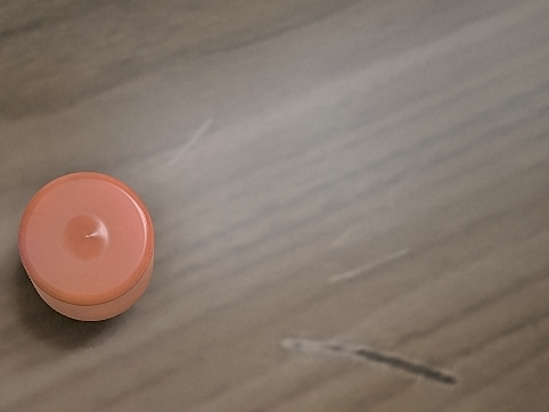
**Set the gripper width for the orange cap: how wide is it? Tell me briefly.**
The orange cap measures 26 millimeters across.

**distance from camera to the orange cap? Tell me briefly.**
The range from the camera to the orange cap is 193 millimeters.

